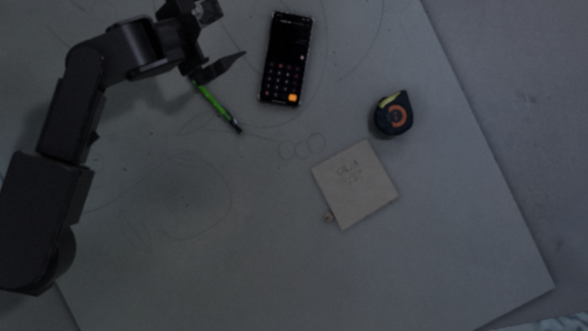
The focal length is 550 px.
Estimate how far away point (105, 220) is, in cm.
95.8
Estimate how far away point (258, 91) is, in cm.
97.5
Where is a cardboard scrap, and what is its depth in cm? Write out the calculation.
Pixel: (353, 184)
Endpoints: (337, 153), (370, 213)
Apparent size = √((370 - 337)² + (213 - 153)²) = 68 px
Physical size ≈ 12.0 cm
Distance = focal length × physical size / apparent size = 550 × 12.0 / 68 = 97.1 cm
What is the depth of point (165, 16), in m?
0.803
